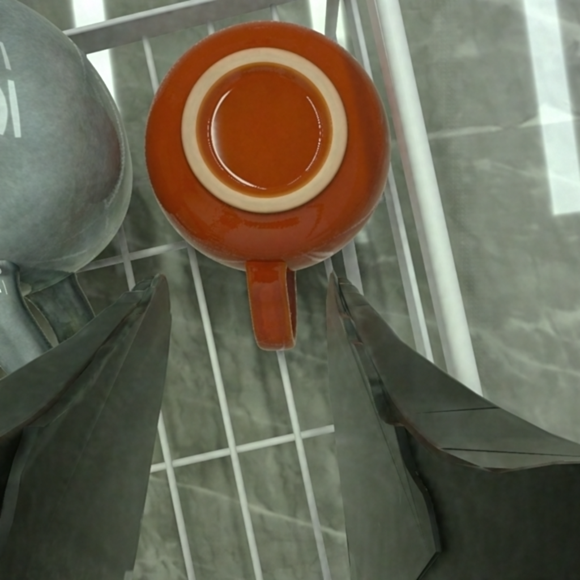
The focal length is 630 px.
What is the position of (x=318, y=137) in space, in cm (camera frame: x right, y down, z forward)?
(0.9, -4.7, 19.3)

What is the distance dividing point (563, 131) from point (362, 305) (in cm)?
21.7

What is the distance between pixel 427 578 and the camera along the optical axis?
0.222 ft

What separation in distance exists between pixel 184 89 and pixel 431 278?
9.6 centimetres

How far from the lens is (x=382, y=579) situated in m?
0.090

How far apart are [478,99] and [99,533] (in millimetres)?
262

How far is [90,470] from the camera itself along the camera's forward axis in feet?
0.307

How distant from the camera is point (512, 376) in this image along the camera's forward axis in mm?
292

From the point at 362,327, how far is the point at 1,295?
11.5 cm

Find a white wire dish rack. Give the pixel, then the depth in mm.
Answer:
[459, 349], 150 mm

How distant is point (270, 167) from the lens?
194 millimetres

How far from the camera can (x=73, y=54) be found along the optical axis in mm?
189

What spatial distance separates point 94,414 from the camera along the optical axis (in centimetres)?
9.3

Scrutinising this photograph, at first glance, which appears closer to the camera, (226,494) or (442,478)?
(442,478)

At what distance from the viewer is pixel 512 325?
29.3 centimetres

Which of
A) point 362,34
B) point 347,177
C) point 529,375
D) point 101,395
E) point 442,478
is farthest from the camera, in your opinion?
point 529,375

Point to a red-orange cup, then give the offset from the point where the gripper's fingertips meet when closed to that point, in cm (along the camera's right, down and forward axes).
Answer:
[248, 135], offset (-0.3, -4.1, 5.8)

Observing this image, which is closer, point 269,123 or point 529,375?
point 269,123

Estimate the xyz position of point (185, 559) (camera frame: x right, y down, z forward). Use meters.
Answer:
(-0.041, 0.106, 0.249)
